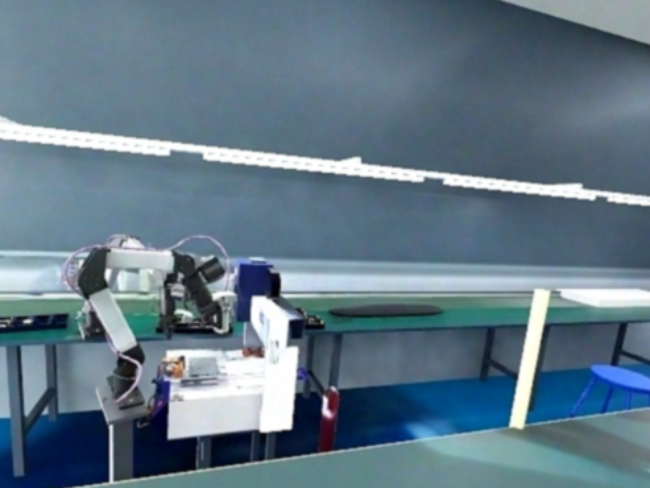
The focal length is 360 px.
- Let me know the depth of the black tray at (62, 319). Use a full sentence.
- The range from the camera to the black tray at (62, 319) is 5.2 feet.
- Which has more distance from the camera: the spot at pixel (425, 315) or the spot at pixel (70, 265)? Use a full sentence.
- For the spot at pixel (70, 265) versus the spot at pixel (425, 315), the deeper object is the spot at pixel (425, 315).
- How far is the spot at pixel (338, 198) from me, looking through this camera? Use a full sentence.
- Looking through the camera, the spot at pixel (338, 198) is about 8.2 feet away.
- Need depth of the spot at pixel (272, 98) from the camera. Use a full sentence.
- Along the camera's viewing axis, the spot at pixel (272, 98) is 7.4 feet out.
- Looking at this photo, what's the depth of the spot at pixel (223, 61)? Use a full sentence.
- Looking through the camera, the spot at pixel (223, 61) is about 7.0 feet away.
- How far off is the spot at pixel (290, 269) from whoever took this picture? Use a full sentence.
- From the lens, the spot at pixel (290, 269) is about 8.0 feet away.
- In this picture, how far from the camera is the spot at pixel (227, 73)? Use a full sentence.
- The range from the camera to the spot at pixel (227, 73) is 7.1 feet.
